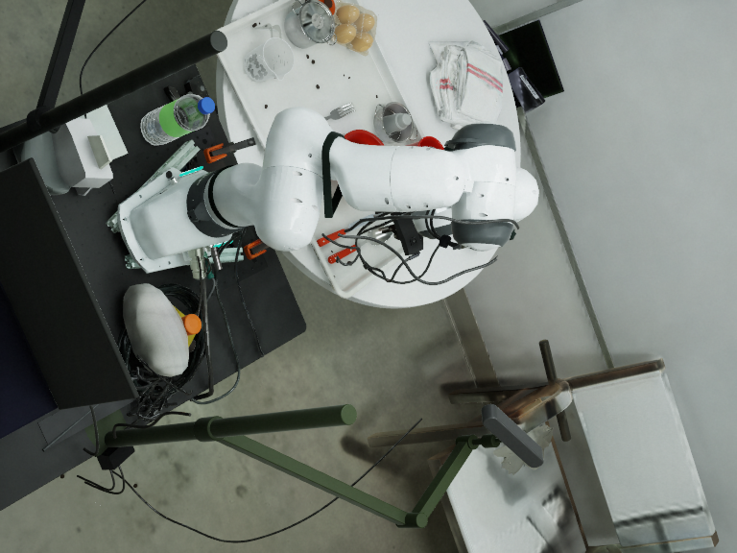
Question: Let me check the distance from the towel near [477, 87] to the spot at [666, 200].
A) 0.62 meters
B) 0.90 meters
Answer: A

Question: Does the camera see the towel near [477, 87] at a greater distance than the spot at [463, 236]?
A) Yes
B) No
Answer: A

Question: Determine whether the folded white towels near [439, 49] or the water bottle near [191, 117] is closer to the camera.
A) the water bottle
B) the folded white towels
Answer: A

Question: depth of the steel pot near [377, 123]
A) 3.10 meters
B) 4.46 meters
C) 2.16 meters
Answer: A

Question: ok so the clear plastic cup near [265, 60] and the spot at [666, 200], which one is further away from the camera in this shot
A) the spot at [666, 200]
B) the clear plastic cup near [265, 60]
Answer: A

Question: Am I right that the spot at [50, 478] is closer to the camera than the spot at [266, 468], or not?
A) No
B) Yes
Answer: B

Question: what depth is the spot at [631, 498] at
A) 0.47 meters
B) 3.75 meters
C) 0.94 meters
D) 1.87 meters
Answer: B

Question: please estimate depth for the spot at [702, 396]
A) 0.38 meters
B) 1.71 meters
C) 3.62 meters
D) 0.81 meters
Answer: C

